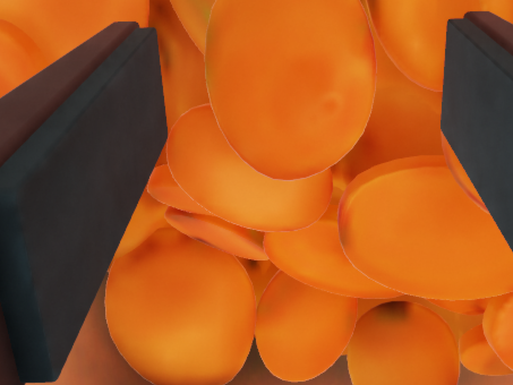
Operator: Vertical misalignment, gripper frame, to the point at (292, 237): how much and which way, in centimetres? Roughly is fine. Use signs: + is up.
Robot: -5
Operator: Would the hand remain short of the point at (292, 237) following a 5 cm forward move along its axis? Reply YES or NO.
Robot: NO
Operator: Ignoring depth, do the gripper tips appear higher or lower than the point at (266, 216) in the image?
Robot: higher
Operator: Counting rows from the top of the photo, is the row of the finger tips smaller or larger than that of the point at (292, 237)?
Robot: smaller
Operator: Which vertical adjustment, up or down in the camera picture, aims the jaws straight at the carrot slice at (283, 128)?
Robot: down
